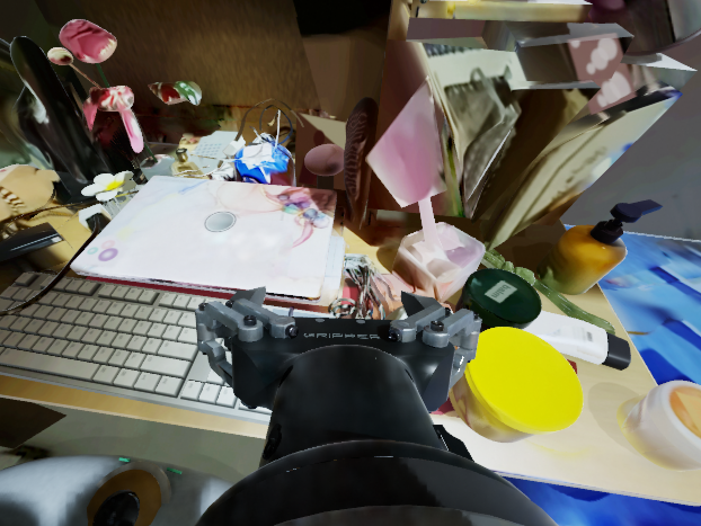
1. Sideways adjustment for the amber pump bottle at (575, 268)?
Right by 31.7 centimetres
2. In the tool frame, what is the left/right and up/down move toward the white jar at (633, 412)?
Right by 29.9 centimetres, down by 13.5 centimetres
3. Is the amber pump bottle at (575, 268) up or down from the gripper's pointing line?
Down
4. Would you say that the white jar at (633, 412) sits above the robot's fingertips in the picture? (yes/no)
No
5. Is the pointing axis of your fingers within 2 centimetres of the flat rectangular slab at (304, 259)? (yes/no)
No
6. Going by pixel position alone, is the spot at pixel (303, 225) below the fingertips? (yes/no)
No
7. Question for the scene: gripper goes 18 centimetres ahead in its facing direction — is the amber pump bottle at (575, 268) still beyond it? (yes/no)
No
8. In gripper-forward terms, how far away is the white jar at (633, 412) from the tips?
1.8 centimetres
